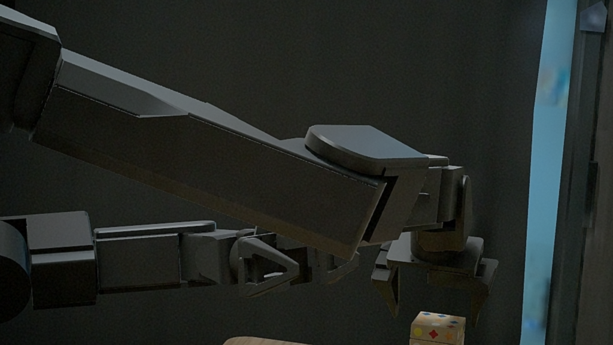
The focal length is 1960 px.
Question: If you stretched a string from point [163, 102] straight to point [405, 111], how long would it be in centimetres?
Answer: 182 cm or so.

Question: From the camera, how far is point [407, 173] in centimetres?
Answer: Approximately 195 cm.

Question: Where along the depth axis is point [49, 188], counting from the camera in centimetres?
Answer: Depth: 388 cm.

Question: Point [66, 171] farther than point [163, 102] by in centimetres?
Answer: My estimate is 203 cm.

